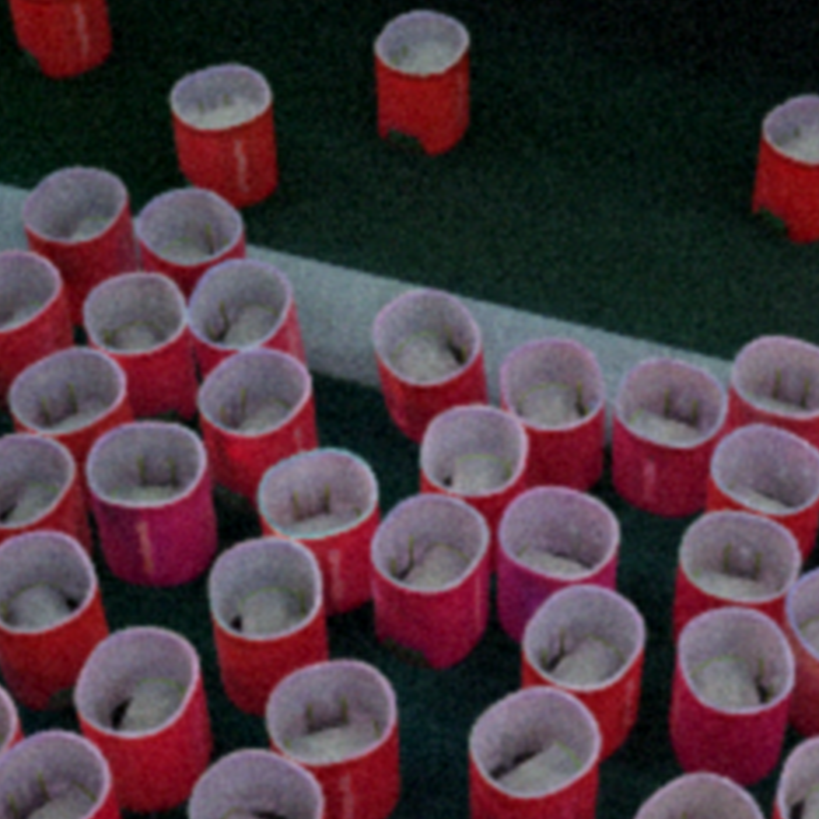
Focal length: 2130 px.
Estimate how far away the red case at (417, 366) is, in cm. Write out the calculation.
Actual size ≈ 2.8 cm
Endpoints: (381, 374), (482, 354)
Size in the image = sqrt((482 - 381)^2 + (374 - 354)^2) = 103 px
Distance = focal length * actual size / size in the image = 2130 * 2.8 / 103 = 57.9 cm
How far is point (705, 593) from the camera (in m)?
0.528
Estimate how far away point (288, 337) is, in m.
0.589
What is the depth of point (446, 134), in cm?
68.6
